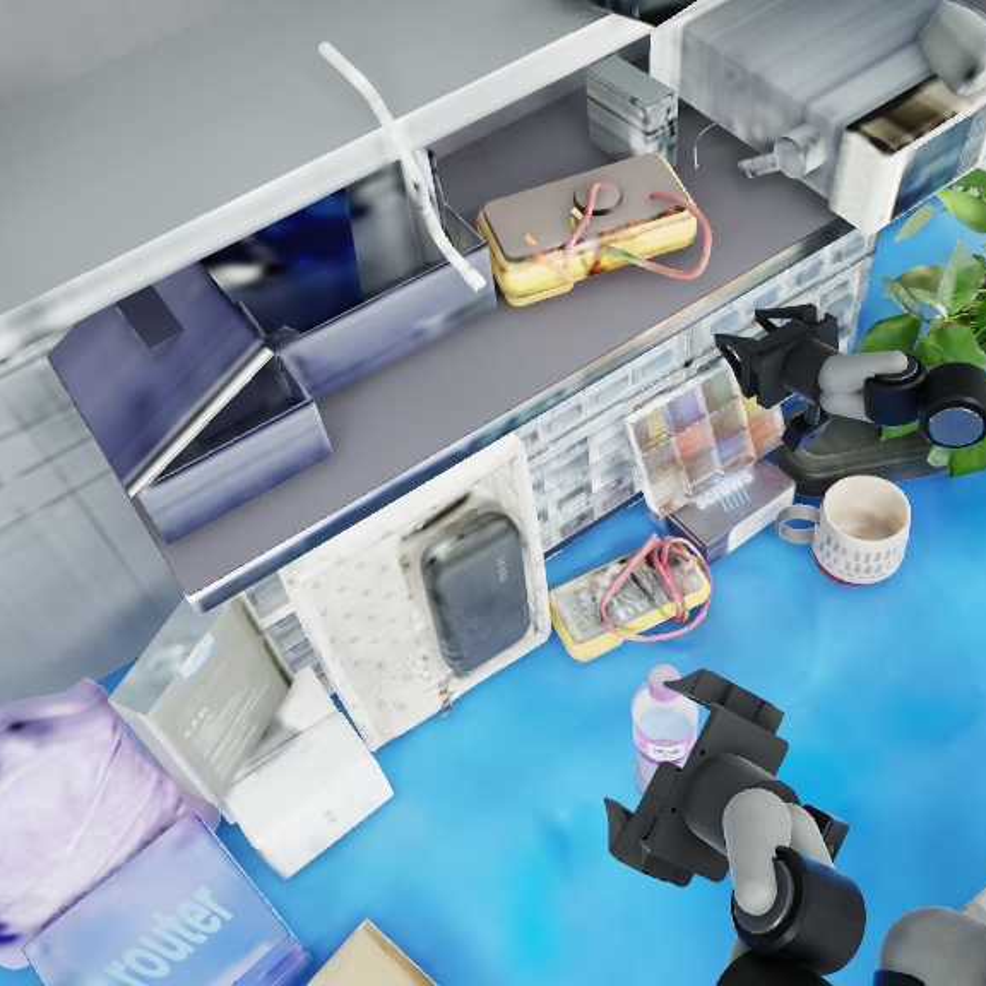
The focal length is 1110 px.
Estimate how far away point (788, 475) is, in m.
1.32
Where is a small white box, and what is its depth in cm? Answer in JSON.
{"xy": [310, 820], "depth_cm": 109.0}
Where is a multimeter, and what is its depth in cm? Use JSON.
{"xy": [653, 221], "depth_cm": 92.2}
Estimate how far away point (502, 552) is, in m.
1.10
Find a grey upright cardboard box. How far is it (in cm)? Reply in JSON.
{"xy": [225, 680], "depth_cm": 104.2}
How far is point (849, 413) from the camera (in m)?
1.09
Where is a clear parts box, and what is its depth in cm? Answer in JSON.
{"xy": [695, 440], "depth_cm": 125.4}
